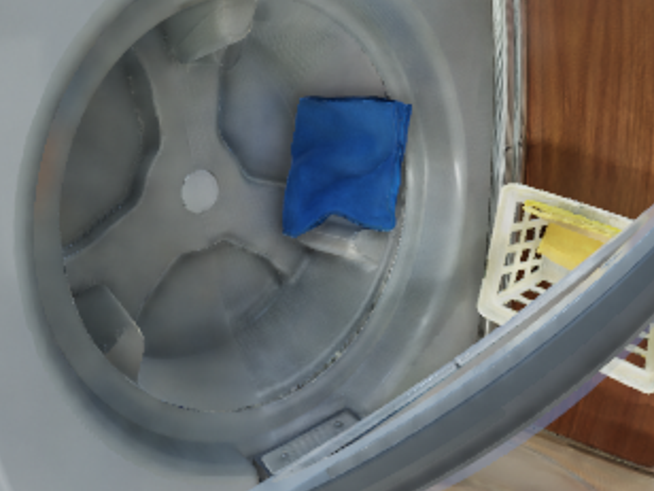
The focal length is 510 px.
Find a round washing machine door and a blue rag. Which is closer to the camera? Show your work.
Round washing machine door: pixel (623, 307), depth ~ 6.7 cm
Blue rag: pixel (330, 166), depth ~ 35.5 cm
Depths: 6.7 < 35.5
Answer: round washing machine door
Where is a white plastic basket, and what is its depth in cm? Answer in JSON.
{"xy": [555, 273], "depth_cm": 36.1}
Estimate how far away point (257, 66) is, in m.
0.349
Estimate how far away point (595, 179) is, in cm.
32.7
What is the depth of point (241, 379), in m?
0.308
